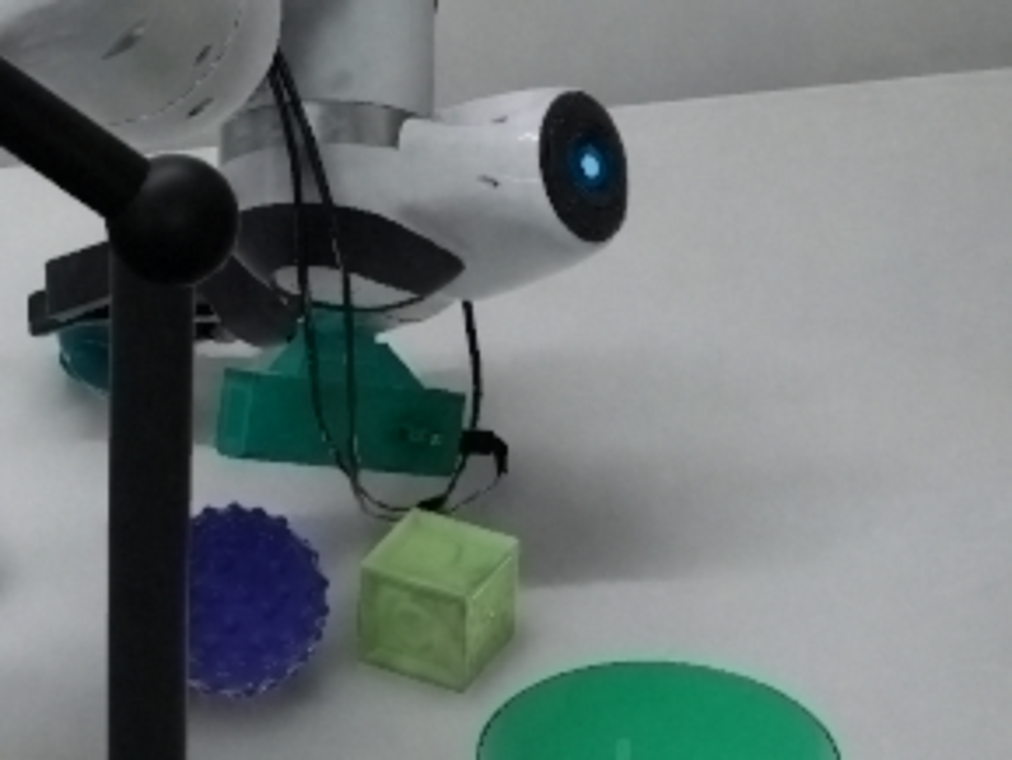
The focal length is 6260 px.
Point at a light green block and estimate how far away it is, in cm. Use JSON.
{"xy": [463, 618], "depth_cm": 277.3}
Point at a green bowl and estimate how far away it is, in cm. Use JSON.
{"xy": [730, 737], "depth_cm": 266.6}
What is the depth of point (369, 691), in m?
2.799
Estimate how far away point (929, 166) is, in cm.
319.2
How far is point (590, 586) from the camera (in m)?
2.868
